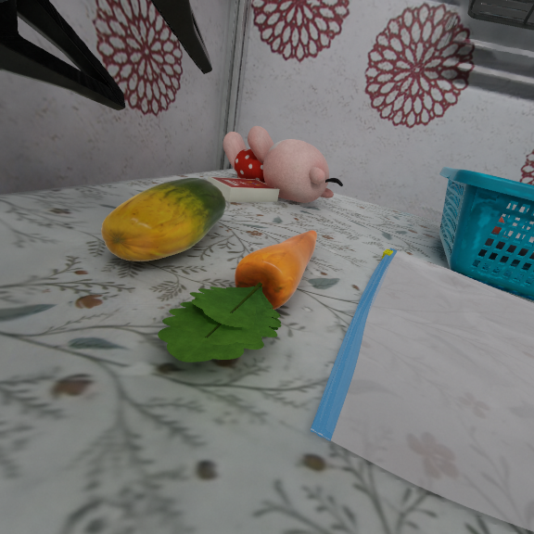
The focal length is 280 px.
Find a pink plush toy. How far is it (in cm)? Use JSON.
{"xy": [300, 168], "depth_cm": 40.3}
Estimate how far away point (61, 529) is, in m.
0.072
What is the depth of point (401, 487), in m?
0.100
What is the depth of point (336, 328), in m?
0.176
